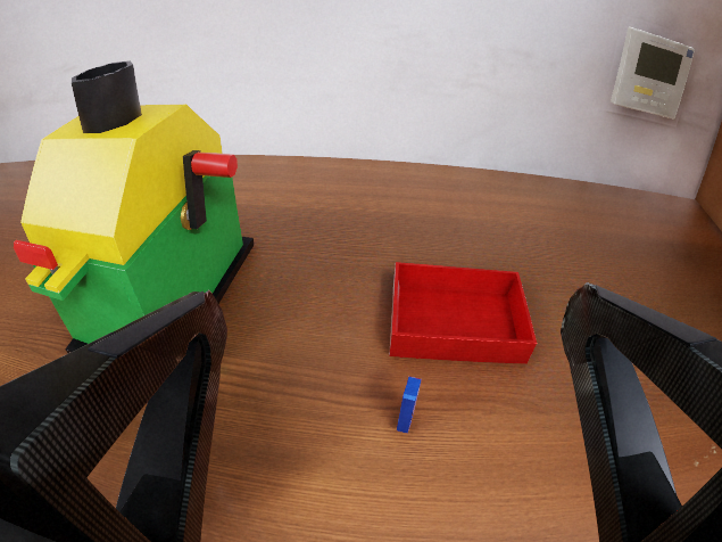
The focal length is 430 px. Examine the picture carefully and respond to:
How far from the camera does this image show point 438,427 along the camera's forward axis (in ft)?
0.99

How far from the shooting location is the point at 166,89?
0.57 m

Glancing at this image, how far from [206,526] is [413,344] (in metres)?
0.21

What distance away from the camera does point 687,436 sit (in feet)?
0.90

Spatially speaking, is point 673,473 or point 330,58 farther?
point 330,58

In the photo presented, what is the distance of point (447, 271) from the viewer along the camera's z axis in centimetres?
39.9

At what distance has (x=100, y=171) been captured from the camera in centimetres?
24.6

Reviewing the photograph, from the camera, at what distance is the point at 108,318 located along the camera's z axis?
293 mm

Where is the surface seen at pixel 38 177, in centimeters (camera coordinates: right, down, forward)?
(-24.4, -6.9, 25.4)

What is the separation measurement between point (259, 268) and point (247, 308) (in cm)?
5.7

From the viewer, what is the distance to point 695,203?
1.950ft

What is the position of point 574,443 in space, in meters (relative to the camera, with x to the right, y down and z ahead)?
(0.164, 0.134, 0.284)

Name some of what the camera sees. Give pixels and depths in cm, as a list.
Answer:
- green toy machine (213, 257): 37.8 cm
- red container (455, 314): 38.5 cm
- blue block (405, 417): 27.8 cm
- yellow guard (81, 213): 24.5 cm

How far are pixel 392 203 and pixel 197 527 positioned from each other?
484 millimetres

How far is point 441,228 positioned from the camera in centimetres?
49.6

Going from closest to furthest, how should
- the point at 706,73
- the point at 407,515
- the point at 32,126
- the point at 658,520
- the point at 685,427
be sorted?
1. the point at 658,520
2. the point at 407,515
3. the point at 685,427
4. the point at 706,73
5. the point at 32,126

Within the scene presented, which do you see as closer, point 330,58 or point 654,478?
point 654,478

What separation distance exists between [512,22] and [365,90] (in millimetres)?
224
